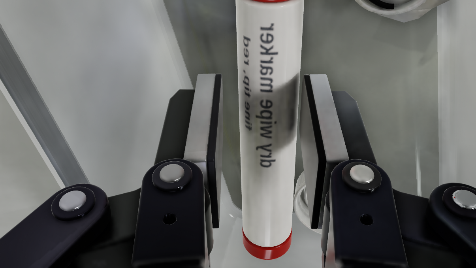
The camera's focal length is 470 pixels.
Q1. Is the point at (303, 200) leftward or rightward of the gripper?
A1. right

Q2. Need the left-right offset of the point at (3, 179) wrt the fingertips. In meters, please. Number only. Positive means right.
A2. -0.110

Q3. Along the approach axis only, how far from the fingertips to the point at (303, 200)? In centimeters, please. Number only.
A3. 1.2

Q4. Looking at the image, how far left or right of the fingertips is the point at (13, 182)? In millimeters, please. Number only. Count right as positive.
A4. -105

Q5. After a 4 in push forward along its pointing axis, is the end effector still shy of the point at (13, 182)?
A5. No

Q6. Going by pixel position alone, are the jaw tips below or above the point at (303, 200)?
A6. Above

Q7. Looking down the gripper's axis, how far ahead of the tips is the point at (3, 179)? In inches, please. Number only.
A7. 1.4

